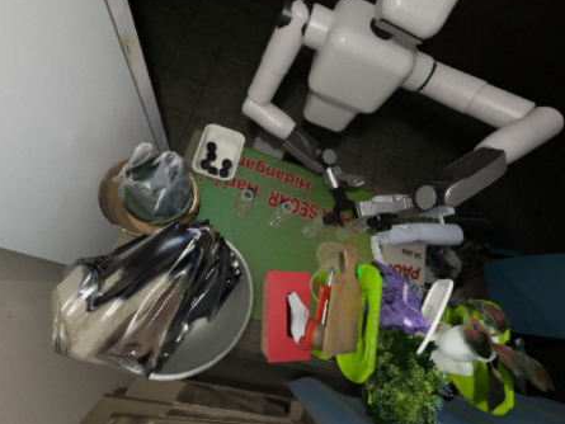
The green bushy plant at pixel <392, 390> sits 55.2 cm from the camera.
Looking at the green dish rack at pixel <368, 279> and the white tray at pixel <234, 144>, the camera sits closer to the green dish rack.
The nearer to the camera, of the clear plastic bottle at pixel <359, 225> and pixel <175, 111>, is the clear plastic bottle at pixel <359, 225>.
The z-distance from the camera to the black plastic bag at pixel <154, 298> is 42.8 cm.
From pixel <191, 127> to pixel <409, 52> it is 151.9 cm.
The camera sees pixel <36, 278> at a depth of 58.6 cm.
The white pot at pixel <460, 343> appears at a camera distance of 67.2 cm.
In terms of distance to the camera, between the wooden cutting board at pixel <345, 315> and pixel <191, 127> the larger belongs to pixel <191, 127>.
